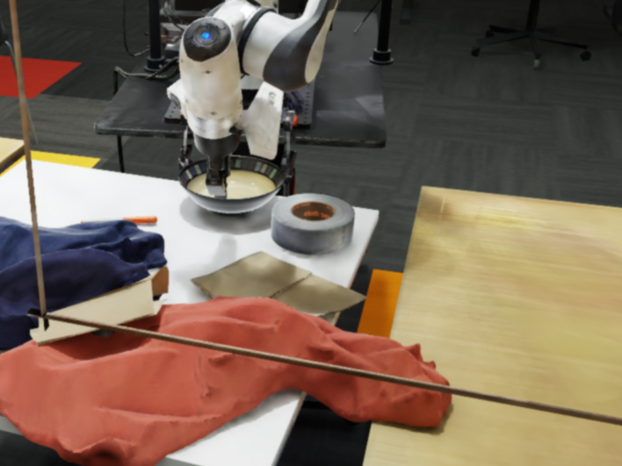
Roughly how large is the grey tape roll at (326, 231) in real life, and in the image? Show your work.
Actual size ≈ 14.2 cm
Edge pixels: (271, 222), (353, 225)
Apparent size = √((353 − 271)² + (225 − 222)²) = 82 px
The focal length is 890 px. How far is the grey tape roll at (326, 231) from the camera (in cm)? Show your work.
Distance from the camera = focal length × actual size ÷ apparent size = 890 × 14.2 ÷ 82 = 154.1 cm
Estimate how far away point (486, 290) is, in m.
1.42
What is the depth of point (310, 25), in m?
1.27
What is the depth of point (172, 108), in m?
1.88
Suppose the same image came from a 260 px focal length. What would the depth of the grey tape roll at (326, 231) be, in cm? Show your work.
Distance from the camera = focal length × actual size ÷ apparent size = 260 × 14.2 ÷ 82 = 45.0 cm
